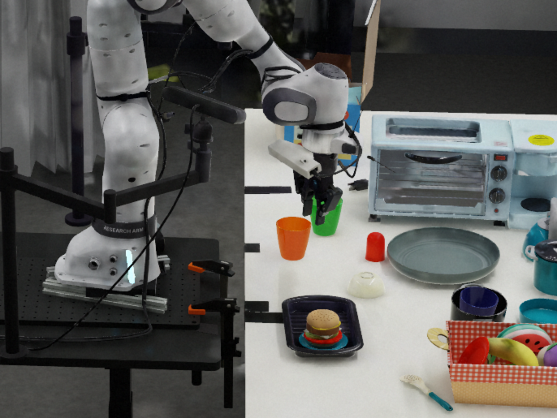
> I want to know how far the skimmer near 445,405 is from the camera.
3.89 m, roughly.
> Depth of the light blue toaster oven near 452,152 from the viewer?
4.58 m.
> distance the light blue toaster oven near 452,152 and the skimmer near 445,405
Somewhere around 0.86 m.
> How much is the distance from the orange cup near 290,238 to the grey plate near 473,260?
Straight line: 0.41 m.
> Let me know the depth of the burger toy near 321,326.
Approximately 4.07 m.
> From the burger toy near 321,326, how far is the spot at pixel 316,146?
It comes to 0.40 m.
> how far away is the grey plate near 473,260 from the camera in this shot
4.48 m, roughly.
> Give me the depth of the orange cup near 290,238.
About 4.44 m from the camera.
